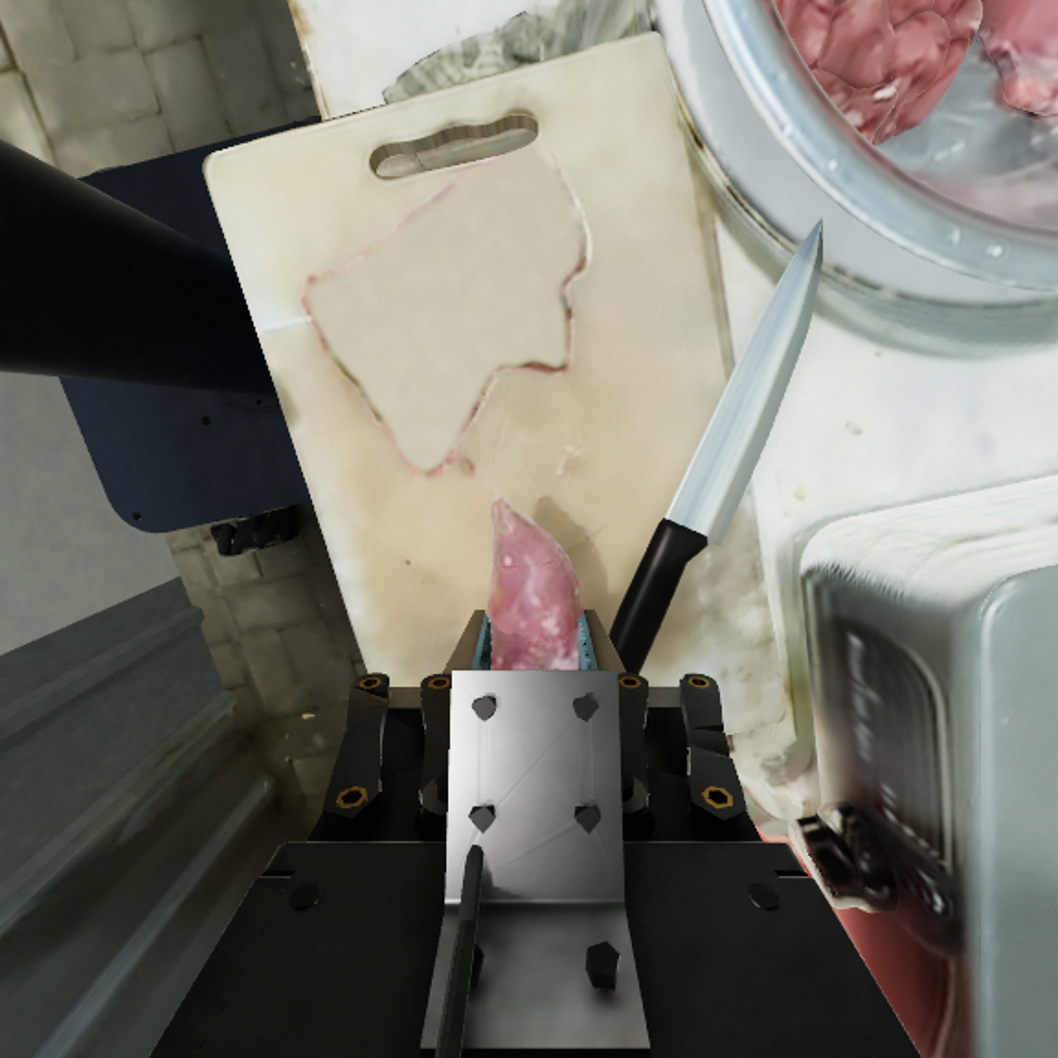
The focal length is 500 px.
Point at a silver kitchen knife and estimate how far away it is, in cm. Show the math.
Location: (774, 351)
Endpoints: (703, 434), (758, 460)
Span in the image = √((758 − 703)² + (460 − 434)²) = 61 px
Real span ≈ 3.1 cm
Depth = focal length × real span / span in the image = 500 × 3.1 / 61 = 25.4 cm
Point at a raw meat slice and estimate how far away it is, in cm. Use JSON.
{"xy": [518, 535], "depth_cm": 19.3}
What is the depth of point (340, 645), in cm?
108.6
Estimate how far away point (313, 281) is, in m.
0.23
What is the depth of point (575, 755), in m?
0.08
